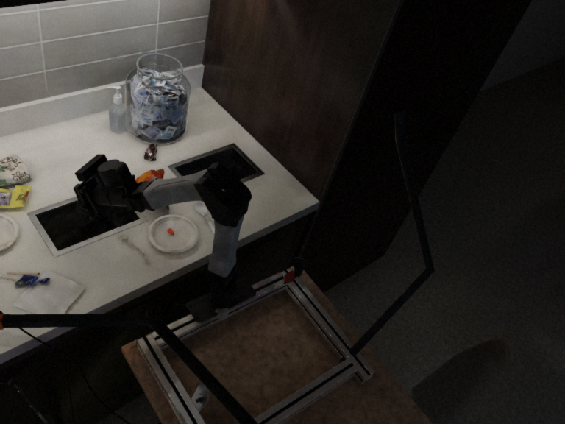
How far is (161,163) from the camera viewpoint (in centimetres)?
178.5

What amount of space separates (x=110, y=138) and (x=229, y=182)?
0.799m

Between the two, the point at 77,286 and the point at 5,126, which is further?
the point at 5,126

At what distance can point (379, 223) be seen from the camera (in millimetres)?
2496

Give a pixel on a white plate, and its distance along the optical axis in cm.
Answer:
(180, 224), 161.0 cm

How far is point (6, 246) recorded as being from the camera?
140.3 cm

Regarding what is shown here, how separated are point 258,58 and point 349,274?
135.5 cm

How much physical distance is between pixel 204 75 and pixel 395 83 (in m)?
0.833

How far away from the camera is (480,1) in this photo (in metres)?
1.632

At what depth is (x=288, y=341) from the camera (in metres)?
1.470

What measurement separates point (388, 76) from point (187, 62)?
2.781ft

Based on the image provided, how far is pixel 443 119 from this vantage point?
2122 millimetres

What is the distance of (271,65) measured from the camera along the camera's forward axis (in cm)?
177.1

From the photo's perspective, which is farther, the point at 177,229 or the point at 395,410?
the point at 177,229

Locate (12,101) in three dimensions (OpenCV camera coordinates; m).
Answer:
(-0.861, -0.351, 1.661)

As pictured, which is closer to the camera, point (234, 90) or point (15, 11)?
point (15, 11)

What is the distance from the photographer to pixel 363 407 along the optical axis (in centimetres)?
138.5

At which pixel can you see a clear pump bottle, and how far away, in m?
[116, 110], 1.771 m

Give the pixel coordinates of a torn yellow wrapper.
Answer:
[4,196]

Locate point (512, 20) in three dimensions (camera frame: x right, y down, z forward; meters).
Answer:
(0.840, -0.698, 1.902)

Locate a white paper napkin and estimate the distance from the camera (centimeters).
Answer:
(56, 288), 136.7 centimeters
